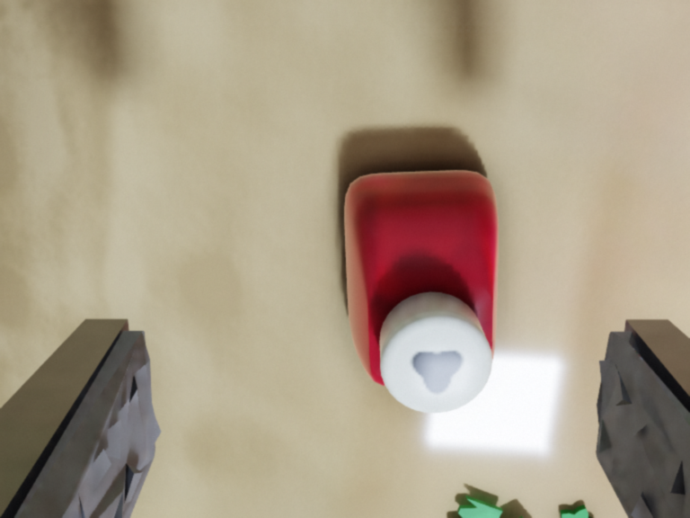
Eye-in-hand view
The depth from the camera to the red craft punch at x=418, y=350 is 4.3 inches.
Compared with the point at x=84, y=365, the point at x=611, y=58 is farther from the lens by 2.1 inches.
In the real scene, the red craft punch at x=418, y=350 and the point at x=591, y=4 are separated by 2.4 inches, point to point.
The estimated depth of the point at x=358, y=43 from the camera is 4.9 inches.
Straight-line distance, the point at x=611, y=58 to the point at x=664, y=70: 0.3 inches.
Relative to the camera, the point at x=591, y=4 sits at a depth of 4.9 inches.
